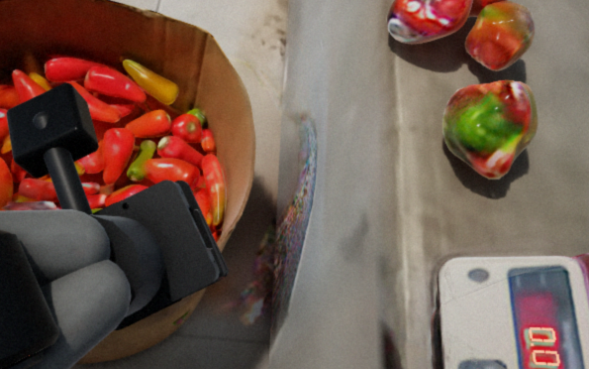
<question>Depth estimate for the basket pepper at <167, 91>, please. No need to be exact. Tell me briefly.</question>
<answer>It's about 72 cm away.</answer>
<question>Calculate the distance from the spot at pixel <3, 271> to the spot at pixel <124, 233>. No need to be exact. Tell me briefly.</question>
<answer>roughly 7 cm</answer>
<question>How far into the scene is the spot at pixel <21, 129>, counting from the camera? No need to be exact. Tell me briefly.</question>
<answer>Its depth is about 31 cm.</answer>
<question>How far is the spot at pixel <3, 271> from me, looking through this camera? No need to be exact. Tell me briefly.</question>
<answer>The spot at pixel <3, 271> sits about 20 cm away.</answer>
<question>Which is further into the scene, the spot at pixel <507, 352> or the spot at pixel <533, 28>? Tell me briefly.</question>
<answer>Farther: the spot at pixel <533, 28></answer>
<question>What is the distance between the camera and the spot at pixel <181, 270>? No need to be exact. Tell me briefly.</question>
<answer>Approximately 31 cm.</answer>
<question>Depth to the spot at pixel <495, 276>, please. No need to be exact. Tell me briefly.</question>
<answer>It's 35 cm away.</answer>
